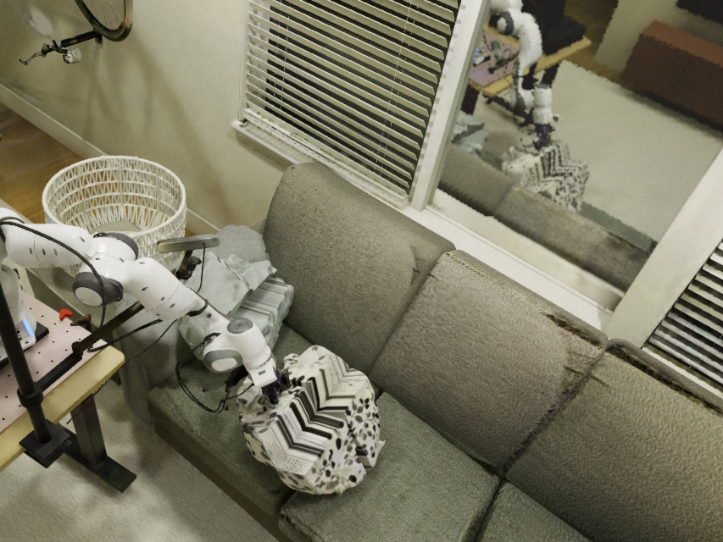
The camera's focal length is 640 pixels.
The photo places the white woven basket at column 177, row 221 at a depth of 2.47m.
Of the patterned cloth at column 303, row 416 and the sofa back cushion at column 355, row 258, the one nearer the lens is the patterned cloth.
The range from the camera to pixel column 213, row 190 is 3.18m.
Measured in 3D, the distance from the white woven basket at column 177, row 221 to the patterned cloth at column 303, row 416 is 0.95m.
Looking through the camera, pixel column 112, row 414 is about 2.63m away.
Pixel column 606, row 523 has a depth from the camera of 2.06m.
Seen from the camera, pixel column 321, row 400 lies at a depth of 2.09m.
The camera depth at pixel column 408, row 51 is 2.14m.
